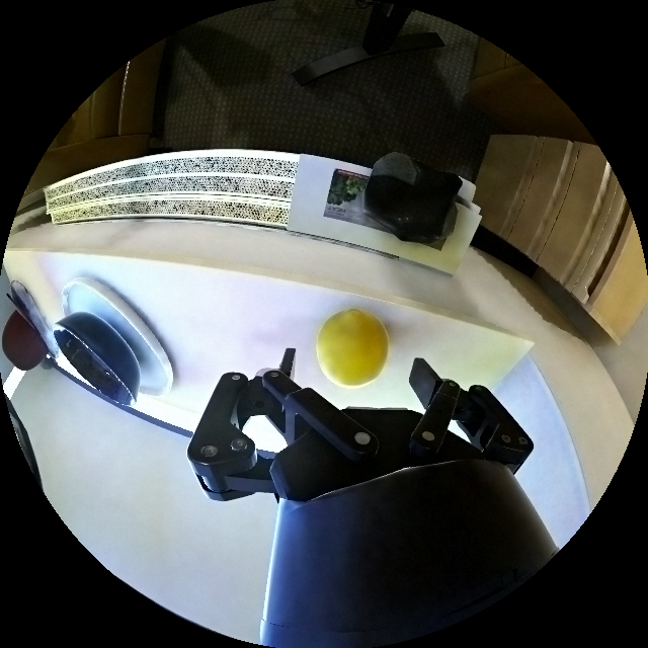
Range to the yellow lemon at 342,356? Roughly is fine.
about 17 cm
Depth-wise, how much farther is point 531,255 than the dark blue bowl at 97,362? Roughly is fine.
about 14 cm
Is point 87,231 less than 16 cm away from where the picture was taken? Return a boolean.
false
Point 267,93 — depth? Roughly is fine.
about 52 cm
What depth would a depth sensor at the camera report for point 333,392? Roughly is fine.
about 31 cm
